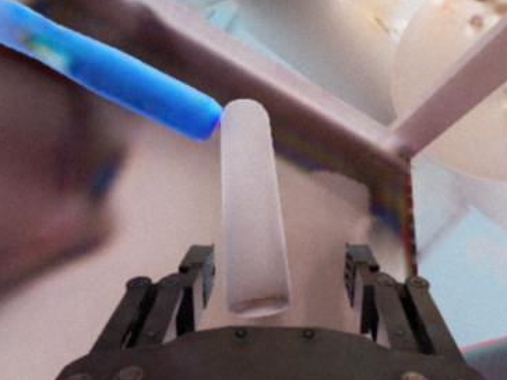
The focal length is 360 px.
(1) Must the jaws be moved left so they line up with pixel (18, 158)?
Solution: Yes.
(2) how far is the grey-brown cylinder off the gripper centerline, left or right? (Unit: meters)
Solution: Maybe 0.018 m to the left.
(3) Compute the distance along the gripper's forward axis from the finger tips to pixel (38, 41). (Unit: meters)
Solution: Pixel (38, 41): 0.087 m.
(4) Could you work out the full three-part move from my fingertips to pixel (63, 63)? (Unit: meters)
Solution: Move the gripper 0.128 m to the left, 0.077 m up and 0.087 m forward.
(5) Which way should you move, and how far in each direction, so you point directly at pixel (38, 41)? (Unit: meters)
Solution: Adjust 0.141 m to the left and 0.090 m up.
